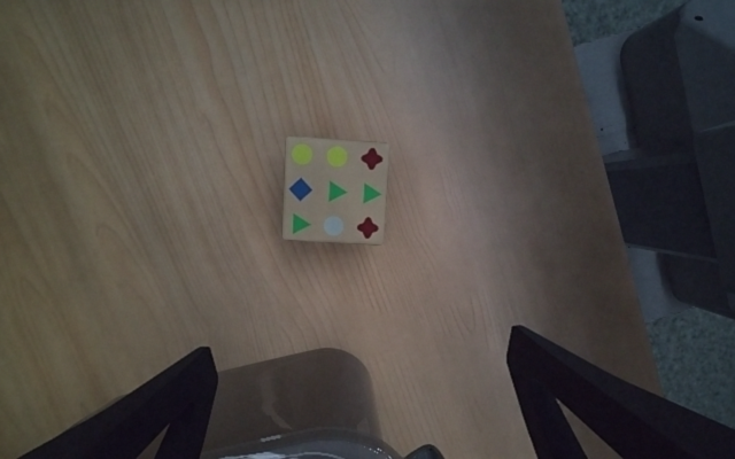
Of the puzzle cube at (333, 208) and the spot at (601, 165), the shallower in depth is the puzzle cube at (333, 208).
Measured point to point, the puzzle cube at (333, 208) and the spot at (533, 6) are 19.8 centimetres apart.
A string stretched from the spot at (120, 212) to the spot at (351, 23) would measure 20.3 centimetres.
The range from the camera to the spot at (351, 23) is 24.4 centimetres.
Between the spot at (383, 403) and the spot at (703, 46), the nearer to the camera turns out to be the spot at (383, 403).
